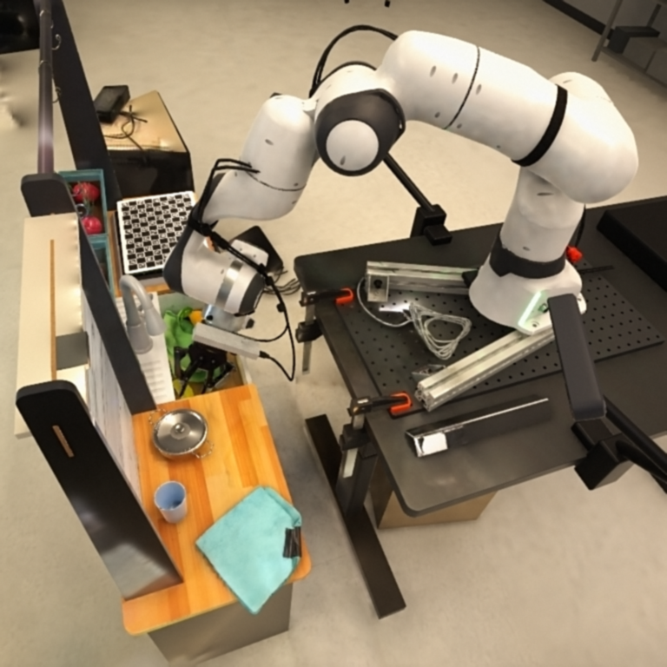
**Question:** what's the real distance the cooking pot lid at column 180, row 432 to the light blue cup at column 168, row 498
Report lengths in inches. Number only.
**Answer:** 4.6

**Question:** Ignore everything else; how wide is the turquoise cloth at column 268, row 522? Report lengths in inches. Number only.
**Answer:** 6.2

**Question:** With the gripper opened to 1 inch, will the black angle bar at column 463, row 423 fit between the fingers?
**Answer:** No.

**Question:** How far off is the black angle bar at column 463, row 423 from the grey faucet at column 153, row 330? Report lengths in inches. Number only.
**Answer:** 22.8

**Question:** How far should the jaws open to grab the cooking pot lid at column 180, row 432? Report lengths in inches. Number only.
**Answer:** 3.9

